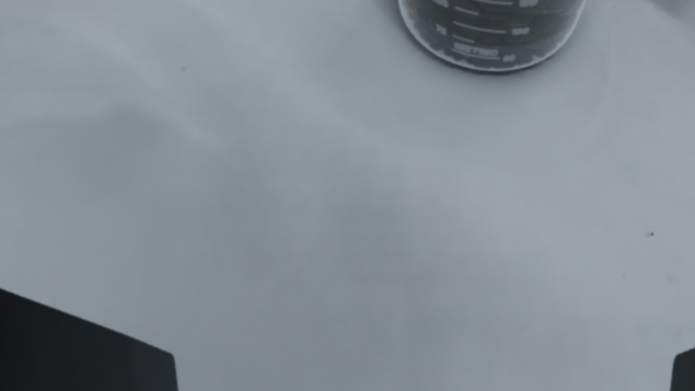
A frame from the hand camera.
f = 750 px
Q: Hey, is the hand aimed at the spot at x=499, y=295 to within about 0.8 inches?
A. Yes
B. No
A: B.
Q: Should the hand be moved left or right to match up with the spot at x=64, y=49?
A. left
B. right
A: A.
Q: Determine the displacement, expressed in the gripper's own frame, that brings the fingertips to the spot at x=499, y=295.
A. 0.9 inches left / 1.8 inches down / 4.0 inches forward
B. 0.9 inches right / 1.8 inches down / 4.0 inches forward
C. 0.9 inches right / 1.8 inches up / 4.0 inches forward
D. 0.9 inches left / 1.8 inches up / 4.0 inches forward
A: B.
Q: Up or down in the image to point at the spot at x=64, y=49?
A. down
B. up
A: B.
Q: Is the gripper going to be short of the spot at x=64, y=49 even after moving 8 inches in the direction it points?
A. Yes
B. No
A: B.
